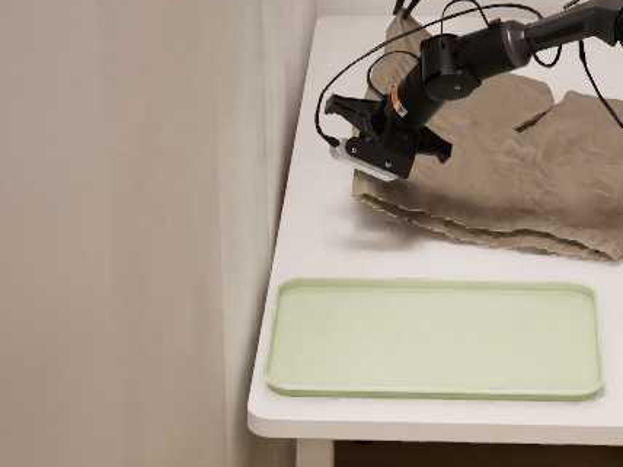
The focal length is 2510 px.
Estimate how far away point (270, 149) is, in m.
3.05
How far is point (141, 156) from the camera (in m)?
2.24
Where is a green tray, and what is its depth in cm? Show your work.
Position in the image: (374, 342)
Endpoints: (269, 336), (600, 342)
Apparent span = √((600 - 269)² + (342 - 336)²) = 331 px
Actual span ≈ 37.9 cm
Distance from the camera = focal length × actual span / apparent span = 2510 × 37.9 / 331 = 287.4 cm
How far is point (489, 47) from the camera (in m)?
2.87
